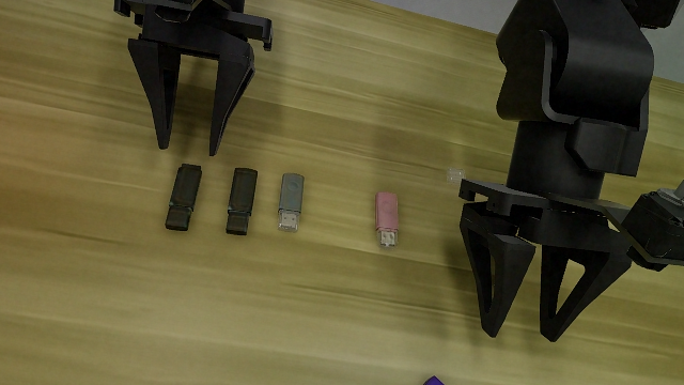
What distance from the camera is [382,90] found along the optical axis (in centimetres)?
46.7

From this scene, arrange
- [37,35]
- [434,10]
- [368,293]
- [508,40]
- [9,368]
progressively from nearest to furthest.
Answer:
1. [9,368]
2. [508,40]
3. [368,293]
4. [37,35]
5. [434,10]

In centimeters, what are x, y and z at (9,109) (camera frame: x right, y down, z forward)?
(-27.1, -6.8, 36.1)

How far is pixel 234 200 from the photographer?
35.5cm

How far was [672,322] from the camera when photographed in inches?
15.67

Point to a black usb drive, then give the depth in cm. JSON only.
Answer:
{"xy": [247, 189], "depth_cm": 36.2}

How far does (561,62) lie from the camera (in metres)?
0.256

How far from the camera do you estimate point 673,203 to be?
20.4cm

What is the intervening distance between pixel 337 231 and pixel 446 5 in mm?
1759

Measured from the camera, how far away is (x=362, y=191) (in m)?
0.396

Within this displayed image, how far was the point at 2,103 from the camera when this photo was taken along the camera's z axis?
36.3 centimetres

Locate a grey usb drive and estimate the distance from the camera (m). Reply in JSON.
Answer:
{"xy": [292, 182], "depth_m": 0.375}

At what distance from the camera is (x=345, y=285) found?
1.141ft

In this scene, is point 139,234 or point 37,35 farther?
point 37,35

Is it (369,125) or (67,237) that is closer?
(67,237)

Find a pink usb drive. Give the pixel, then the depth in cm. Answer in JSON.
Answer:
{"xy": [383, 199], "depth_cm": 38.7}

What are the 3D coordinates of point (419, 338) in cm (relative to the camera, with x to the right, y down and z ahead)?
(5.9, 11.2, 33.9)

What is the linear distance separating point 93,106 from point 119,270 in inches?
6.06

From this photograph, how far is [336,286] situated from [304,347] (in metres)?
0.052

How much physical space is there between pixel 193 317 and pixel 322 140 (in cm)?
19.2
